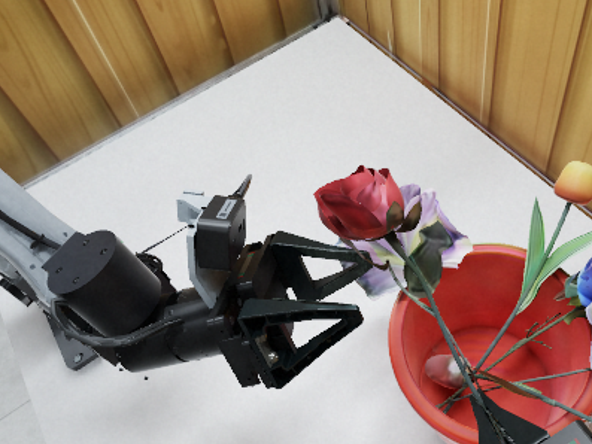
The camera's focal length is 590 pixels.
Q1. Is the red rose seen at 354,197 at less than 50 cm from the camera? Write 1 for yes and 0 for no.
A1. 1

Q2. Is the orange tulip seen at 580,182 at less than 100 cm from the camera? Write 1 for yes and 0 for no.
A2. 1

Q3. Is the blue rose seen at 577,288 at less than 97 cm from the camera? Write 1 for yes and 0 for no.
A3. 1

